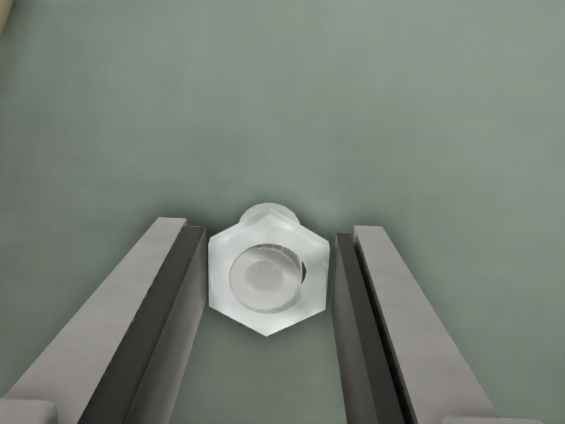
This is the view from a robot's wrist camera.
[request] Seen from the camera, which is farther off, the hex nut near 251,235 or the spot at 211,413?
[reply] the spot at 211,413
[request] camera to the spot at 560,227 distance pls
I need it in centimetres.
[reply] 9.3 centimetres
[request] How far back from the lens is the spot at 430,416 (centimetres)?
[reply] 4.1 centimetres
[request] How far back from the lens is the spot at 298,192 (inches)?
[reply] 3.6 inches
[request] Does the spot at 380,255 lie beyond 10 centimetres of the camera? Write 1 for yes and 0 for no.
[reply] 0
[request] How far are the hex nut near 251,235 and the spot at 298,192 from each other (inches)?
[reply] 0.7 inches
